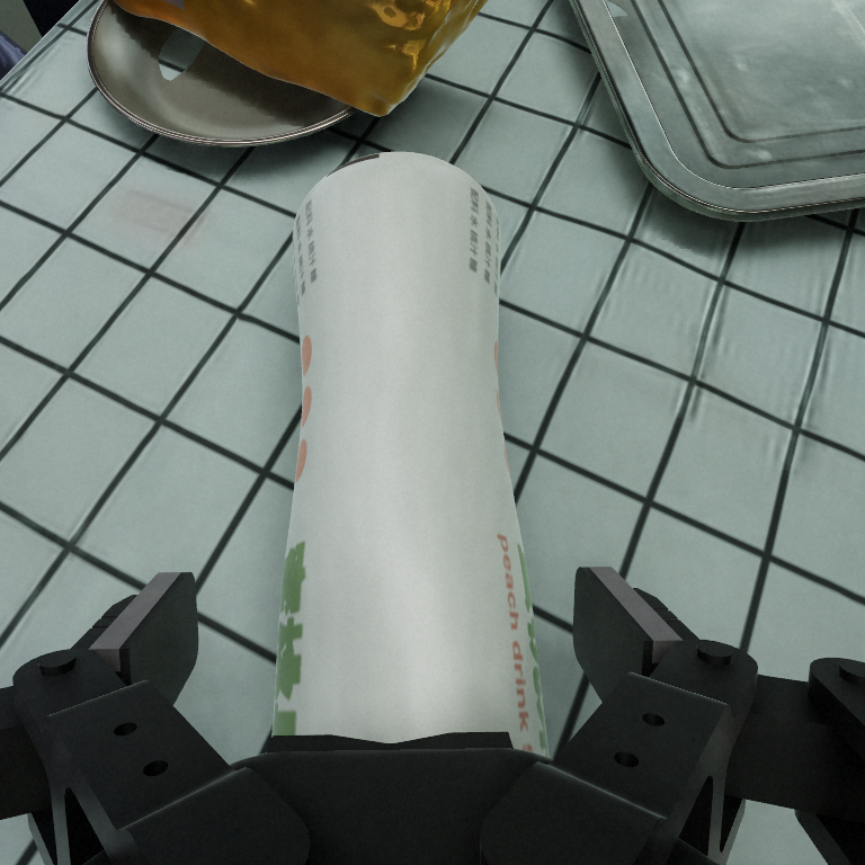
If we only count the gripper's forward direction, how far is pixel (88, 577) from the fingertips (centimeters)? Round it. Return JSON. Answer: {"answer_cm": 4}
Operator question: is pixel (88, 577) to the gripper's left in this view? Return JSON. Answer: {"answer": true}
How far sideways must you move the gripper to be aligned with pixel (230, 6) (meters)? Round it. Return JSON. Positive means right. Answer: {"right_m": -0.06}
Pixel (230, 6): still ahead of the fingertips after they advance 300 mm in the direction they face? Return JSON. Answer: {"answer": false}
